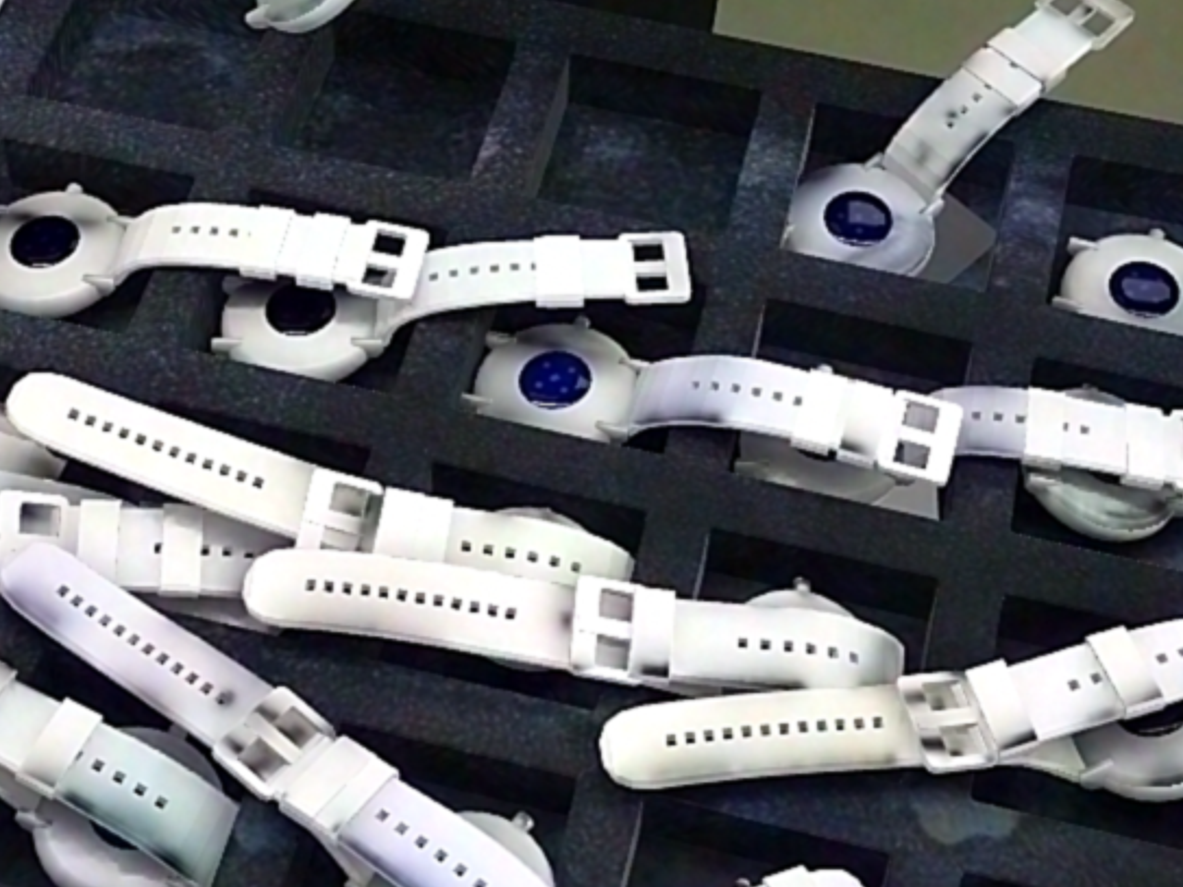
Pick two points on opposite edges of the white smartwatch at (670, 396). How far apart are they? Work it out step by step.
True span ≈ 13.1 cm
Endpoints: (488, 355), (951, 460)
Span in the image = √((951 - 488)² + (460 - 355)²) = 475 px
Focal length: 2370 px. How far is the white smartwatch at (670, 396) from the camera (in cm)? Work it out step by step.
Distance from the camera = focal length × true span / span in the image = 2370 × 13.1 / 475 = 65.4 cm
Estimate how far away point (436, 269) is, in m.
0.655
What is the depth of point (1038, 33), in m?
0.713
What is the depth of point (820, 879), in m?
0.534
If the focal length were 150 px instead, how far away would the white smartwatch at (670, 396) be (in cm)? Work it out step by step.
Distance from the camera = focal length × true span / span in the image = 150 × 13.1 / 475 = 4.1 cm
